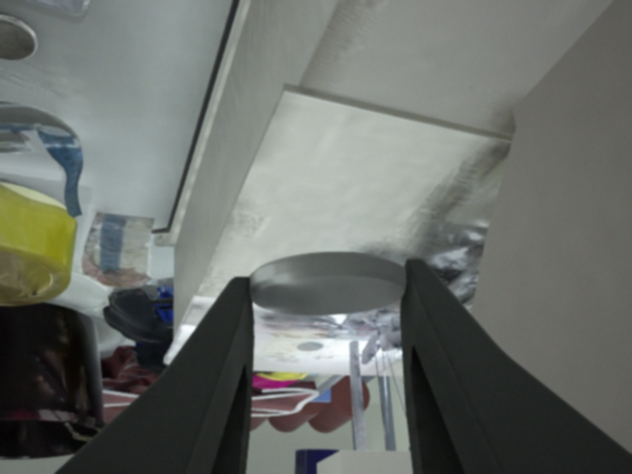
Tell me the along-axis distance from the gripper's tips to the blue bent strip seen at [62, 151]. Give it in cm. Answer in a sentence. Answer: It's 25.6 cm.
Looking at the image, how far left or right of the fingertips is the blue bent strip seen at [62, 151]? Give it in cm. Tell me briefly. Answer: Just about 15.1 cm left.
